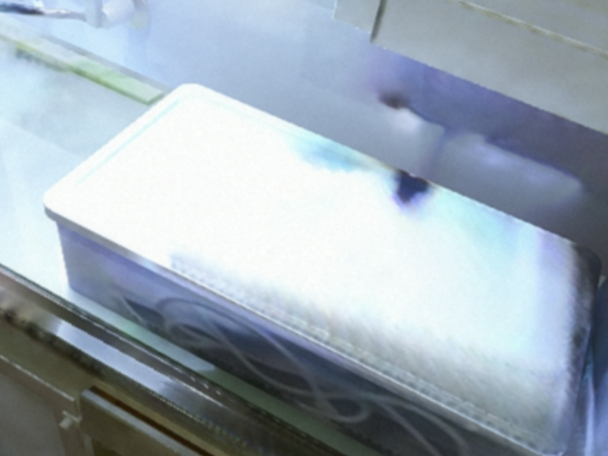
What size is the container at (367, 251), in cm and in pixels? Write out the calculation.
Physical size: about 57.7 cm
Edges: (119, 133), (583, 367)
Apparent size = sqrt((583 - 119)^2 + (367 - 133)^2) = 520 px
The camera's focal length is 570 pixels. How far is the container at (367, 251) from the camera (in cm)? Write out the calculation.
Distance = focal length * physical size / apparent size = 570 * 57.7 / 520 = 63.2 cm
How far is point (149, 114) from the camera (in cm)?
71.9
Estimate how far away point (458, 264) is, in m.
0.629
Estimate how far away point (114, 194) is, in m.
0.629
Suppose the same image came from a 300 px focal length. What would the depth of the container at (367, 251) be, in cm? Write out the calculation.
Distance = focal length * physical size / apparent size = 300 * 57.7 / 520 = 33.3 cm
